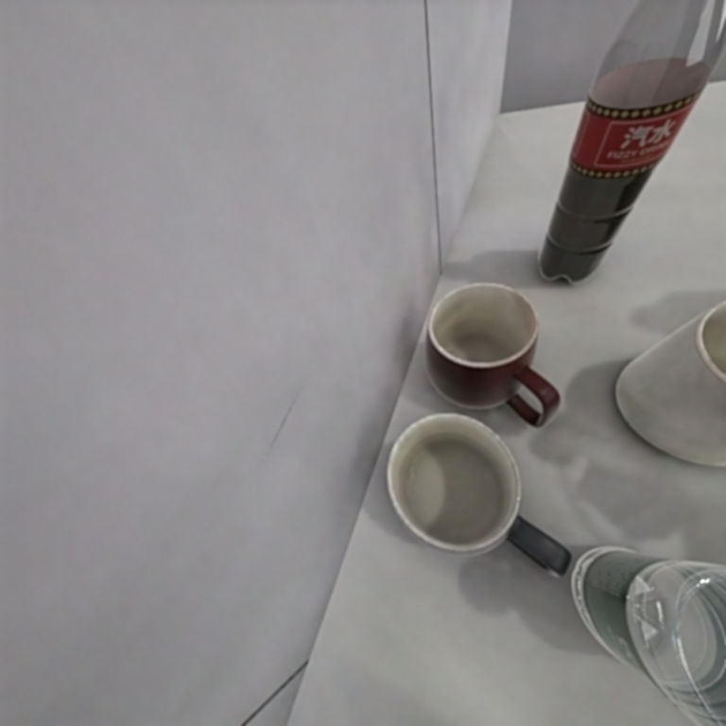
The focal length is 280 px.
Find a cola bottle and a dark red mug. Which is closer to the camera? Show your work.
Cola bottle: at (679, 64), depth ≈ 15.6 cm
Dark red mug: at (472, 333), depth ≈ 27.0 cm
Compare the depths: 15.6 < 27.0
Closer to the camera: cola bottle
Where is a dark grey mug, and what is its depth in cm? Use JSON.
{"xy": [458, 469], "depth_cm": 21.5}
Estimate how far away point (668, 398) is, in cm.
18.6
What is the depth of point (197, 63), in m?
0.07
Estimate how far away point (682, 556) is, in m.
0.19
